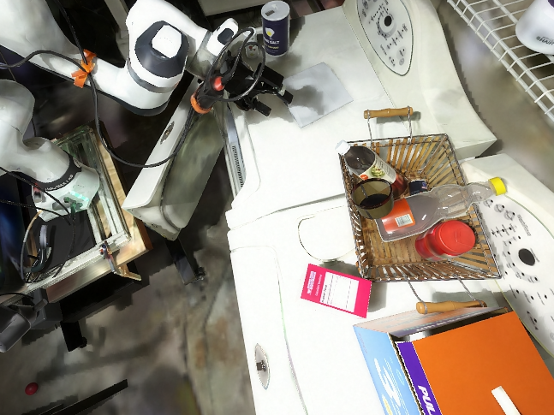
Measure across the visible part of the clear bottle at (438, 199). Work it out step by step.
Actual span ≈ 7.1 cm
Endpoints: (434, 187), (445, 219)
Span in pixels = √((445 − 434)² + (219 − 187)²) = 34 px
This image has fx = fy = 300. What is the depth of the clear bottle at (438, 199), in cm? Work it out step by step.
Distance from the camera = focal length × actual span ÷ span in pixels = 300 × 7.1 ÷ 34 = 62.6 cm
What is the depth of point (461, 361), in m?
0.37
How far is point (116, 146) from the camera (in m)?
2.06
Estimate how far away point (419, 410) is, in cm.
39.9
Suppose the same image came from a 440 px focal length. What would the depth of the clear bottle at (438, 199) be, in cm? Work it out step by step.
Distance from the camera = focal length × actual span ÷ span in pixels = 440 × 7.1 ÷ 34 = 91.9 cm
